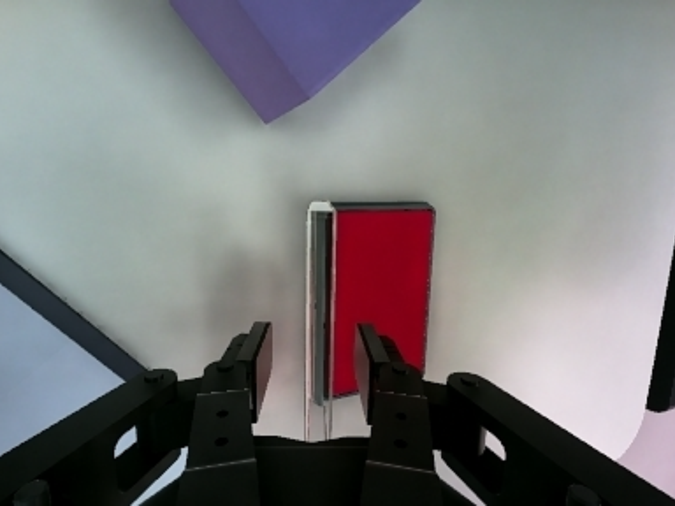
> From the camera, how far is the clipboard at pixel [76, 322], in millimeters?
Close to 169 millimetres.
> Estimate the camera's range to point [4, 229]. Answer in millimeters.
About 154 millimetres.
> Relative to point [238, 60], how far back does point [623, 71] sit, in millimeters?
Point [623, 71] is farther by 143 millimetres.
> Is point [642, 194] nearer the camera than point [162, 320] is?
No
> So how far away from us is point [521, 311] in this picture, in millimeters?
About 298 millimetres.
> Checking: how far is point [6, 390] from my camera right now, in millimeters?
160 millimetres, roughly.
